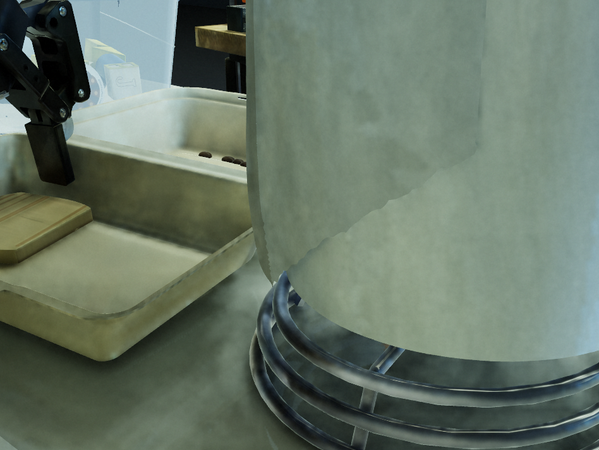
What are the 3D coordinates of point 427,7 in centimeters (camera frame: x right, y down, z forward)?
(3.4, -5.7, 18.2)

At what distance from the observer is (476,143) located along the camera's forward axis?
0.626 feet

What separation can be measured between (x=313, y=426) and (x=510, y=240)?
103 mm

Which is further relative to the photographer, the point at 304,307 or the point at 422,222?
the point at 304,307

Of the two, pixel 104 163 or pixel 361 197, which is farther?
pixel 104 163

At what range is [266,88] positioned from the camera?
0.772 feet

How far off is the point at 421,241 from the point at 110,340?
0.144 meters

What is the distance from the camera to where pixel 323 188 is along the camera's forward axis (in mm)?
221

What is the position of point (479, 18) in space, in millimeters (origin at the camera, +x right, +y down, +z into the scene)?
(46, -53, 178)

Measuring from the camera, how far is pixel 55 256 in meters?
0.378

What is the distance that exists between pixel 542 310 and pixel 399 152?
65mm

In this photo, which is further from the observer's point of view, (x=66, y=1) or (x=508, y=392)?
(x=66, y=1)

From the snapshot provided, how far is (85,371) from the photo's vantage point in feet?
0.969

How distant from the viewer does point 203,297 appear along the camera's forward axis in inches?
13.86

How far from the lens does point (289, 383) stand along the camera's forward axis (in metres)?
0.256

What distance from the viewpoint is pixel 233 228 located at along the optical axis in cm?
38.0

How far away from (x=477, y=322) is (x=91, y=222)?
271mm
